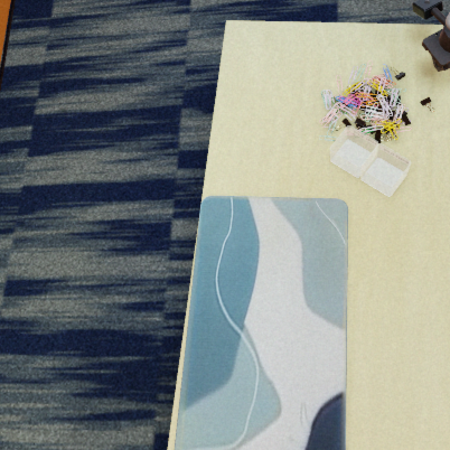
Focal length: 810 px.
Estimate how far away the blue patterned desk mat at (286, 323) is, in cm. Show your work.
Actual span ≈ 30.1 cm
Edge pixels: (188, 322), (346, 325)
Span in the image = √((346 - 188)² + (325 - 322)²) = 158 px
Depth = focal length × actual span / span in the image = 810 × 30.1 / 158 = 154.3 cm
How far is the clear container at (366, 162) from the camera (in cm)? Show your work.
Actual span ≈ 15.4 cm
Edge pixels: (335, 140), (402, 180)
Span in the image = √((402 - 335)² + (180 - 140)²) = 78 px
Depth = focal length × actual span / span in the image = 810 × 15.4 / 78 = 159.9 cm
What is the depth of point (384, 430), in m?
1.440
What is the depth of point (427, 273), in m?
1.548
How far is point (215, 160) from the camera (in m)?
1.728
